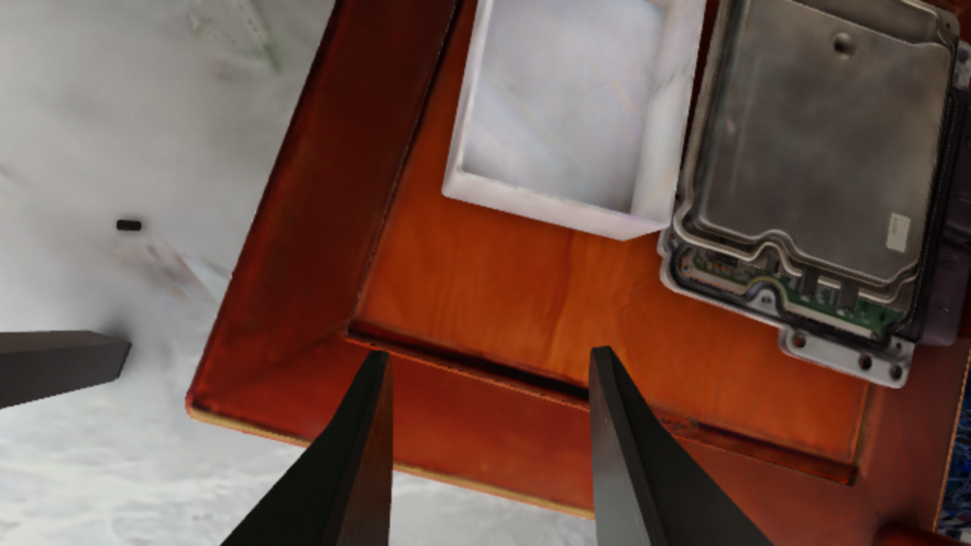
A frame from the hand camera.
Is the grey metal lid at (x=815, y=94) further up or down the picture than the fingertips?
Up

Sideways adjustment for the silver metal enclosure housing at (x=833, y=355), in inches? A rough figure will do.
7 in to the right

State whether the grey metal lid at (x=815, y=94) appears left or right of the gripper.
Right

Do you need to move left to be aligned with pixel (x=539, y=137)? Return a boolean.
False

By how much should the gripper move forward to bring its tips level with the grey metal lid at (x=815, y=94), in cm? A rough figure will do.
22 cm

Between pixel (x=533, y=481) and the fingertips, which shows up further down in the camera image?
Pixel (x=533, y=481)

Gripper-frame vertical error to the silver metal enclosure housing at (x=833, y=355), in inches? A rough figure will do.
4 in down

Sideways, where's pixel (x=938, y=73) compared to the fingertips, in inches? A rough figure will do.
10 in to the right

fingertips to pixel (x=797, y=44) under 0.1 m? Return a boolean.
False

